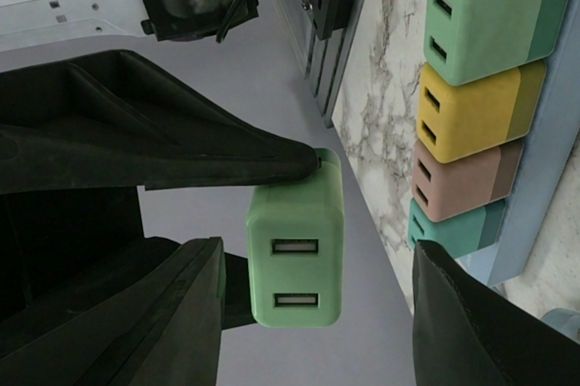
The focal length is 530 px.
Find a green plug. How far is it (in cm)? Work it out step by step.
Location: (311, 269)
Edge pixels: (246, 237), (344, 237)
Size in pixels = 344 - 246 = 98 px
Actual size: about 2.6 cm
Distance from the camera = focal length * actual size / size in pixels = 530 * 2.6 / 98 = 14.1 cm
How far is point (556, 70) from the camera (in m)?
0.215
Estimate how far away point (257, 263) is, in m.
0.146
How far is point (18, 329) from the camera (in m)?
0.164
